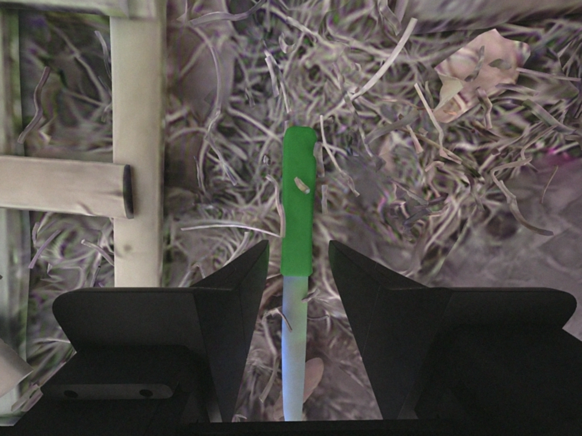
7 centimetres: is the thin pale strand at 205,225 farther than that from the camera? Yes
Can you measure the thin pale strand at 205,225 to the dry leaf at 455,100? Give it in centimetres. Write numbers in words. Twenty centimetres
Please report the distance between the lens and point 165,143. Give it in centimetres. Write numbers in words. Thirteen centimetres
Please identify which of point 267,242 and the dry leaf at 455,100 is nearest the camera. Point 267,242
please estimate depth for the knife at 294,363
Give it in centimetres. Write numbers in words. Fourteen centimetres
